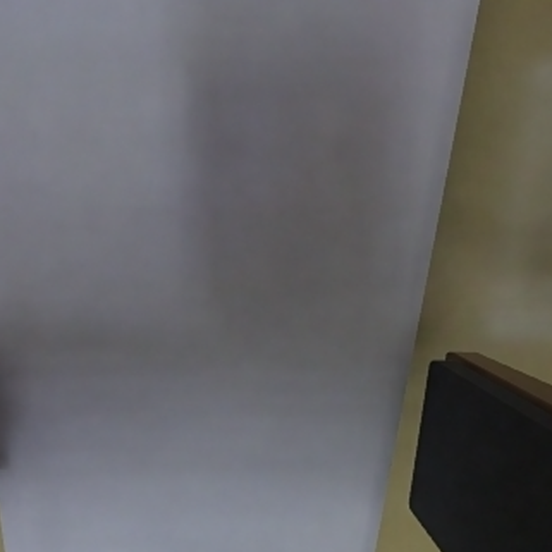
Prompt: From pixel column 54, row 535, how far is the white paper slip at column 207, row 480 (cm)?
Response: Looks like 3.2 centimeters.

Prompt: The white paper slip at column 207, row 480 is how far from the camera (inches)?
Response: It's roughly 2.7 inches from the lens.

